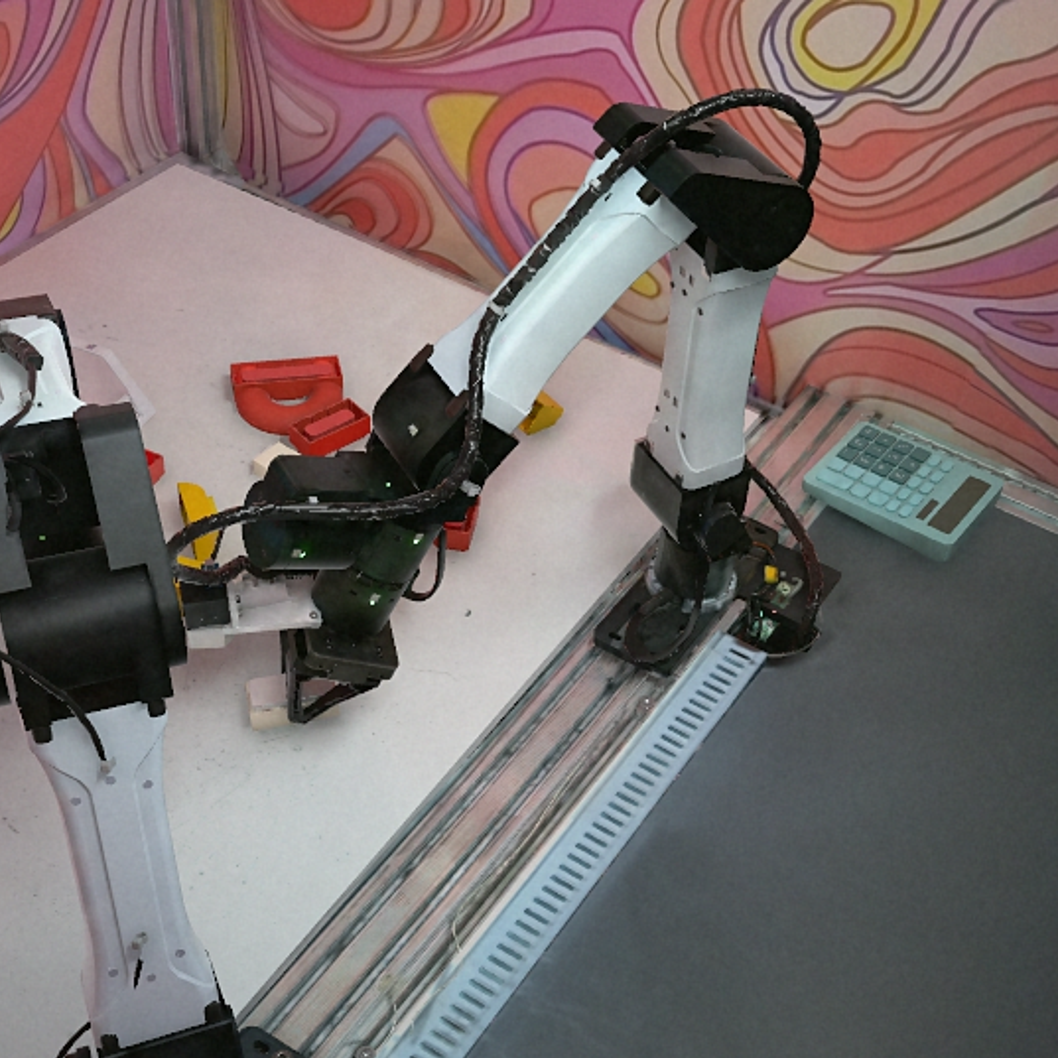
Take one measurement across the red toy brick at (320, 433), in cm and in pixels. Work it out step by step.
Real span ~ 6.9 cm
Edge pixels: (293, 445), (366, 413)
Apparent span = sqrt((366 - 293)**2 + (445 - 413)**2) = 80 px
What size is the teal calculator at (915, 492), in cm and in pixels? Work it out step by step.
Real span ~ 15.0 cm
Edge pixels: (829, 450), (979, 524)
Apparent span = sqrt((979 - 829)**2 + (524 - 450)**2) = 167 px
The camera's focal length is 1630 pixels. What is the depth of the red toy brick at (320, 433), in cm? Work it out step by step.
Depth = focal length * real span / apparent span = 1630 * 6.9 / 80 = 140.6 cm
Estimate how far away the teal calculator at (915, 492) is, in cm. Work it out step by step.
Depth = focal length * real span / apparent span = 1630 * 15.0 / 167 = 146.4 cm
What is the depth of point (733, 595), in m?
1.321
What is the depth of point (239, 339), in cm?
151.0
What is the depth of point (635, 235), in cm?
99.8
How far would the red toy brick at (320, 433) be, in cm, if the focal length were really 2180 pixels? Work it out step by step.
Depth = focal length * real span / apparent span = 2180 * 6.9 / 80 = 188.0 cm
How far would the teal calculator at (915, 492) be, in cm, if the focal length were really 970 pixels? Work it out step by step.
Depth = focal length * real span / apparent span = 970 * 15.0 / 167 = 87.1 cm
